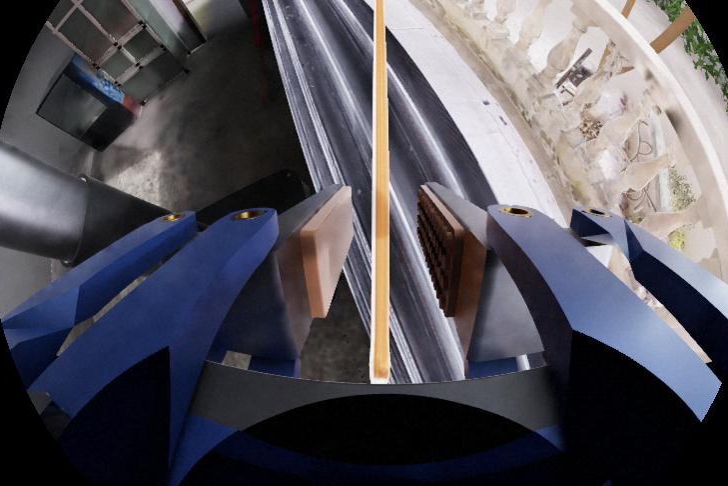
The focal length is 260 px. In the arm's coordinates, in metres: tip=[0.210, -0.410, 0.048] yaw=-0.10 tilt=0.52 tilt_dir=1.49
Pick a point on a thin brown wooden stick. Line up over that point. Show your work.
Thin brown wooden stick: pixel (381, 182)
Where the gripper would land: (385, 221)
Offset right in the picture ≈ -0.002 m
Offset up in the picture ≈ 0.018 m
Picture right, in the arm's axes = (cos(yaw), sin(yaw)) = (cos(-0.10), sin(-0.10)) = (0.995, -0.100)
Picture up, in the arm's axes = (-sin(yaw), cos(yaw)) = (0.100, 0.995)
Move = offset right × picture right + offset up × picture up = -0.002 × (0.995, -0.100) + 0.018 × (0.100, 0.995) = (0.000, 0.018) m
Target = tip + move = (0.210, -0.410) + (0.000, 0.018) = (0.210, -0.392) m
Length of the move = √(0.000² + 0.018²) = 0.018 m
Lined up to begin with (within 0.02 m)? 0.018 < 0.02, so yes
